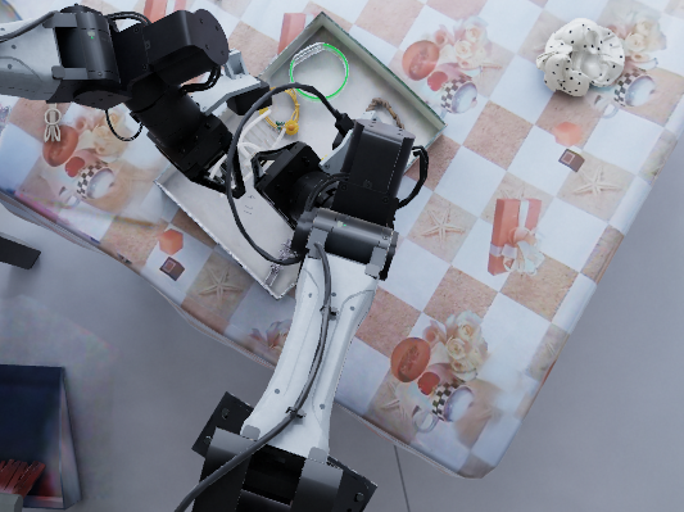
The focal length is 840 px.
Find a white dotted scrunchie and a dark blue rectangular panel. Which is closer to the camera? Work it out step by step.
White dotted scrunchie: pixel (590, 60), depth ≈ 102.1 cm
Dark blue rectangular panel: pixel (37, 398), depth ≈ 158.4 cm
Comparison: 102.1 < 158.4
Closer: white dotted scrunchie
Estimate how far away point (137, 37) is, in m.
0.793
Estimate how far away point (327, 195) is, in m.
0.797
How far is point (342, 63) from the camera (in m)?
1.049
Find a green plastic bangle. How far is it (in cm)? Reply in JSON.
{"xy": [318, 48], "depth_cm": 103.3}
